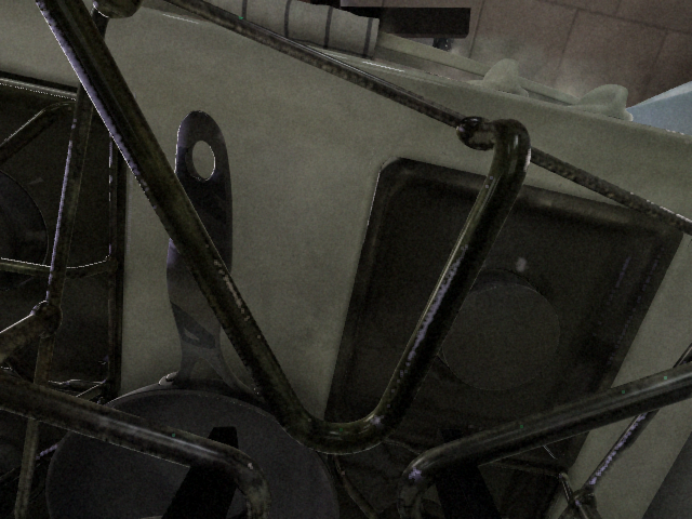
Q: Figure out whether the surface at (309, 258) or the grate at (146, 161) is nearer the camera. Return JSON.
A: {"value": "grate at (146, 161)"}
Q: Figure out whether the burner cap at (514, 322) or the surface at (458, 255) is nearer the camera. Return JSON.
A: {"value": "surface at (458, 255)"}
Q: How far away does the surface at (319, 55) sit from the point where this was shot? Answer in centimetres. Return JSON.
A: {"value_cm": 8.4}
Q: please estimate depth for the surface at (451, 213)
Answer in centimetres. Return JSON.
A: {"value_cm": 23.8}
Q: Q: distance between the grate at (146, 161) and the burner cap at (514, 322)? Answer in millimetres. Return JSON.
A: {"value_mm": 239}
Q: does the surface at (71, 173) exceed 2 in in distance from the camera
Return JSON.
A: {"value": true}
